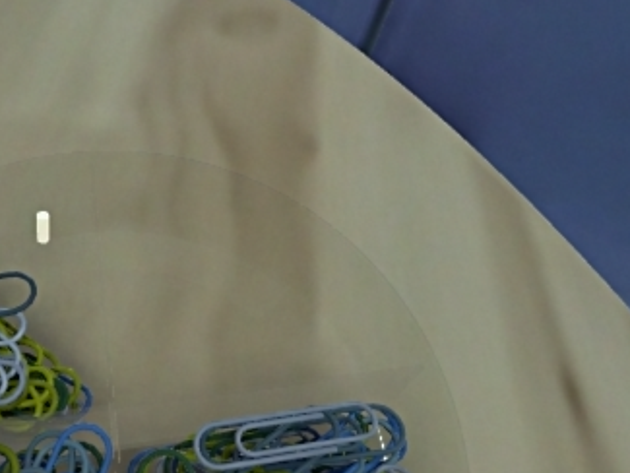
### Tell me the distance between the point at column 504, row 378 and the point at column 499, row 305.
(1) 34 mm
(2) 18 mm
2

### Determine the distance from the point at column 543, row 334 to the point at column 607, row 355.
13 mm

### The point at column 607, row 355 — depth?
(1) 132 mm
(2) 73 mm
1

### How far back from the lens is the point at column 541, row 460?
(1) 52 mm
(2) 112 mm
2

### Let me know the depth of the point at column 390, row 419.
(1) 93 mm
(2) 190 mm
1

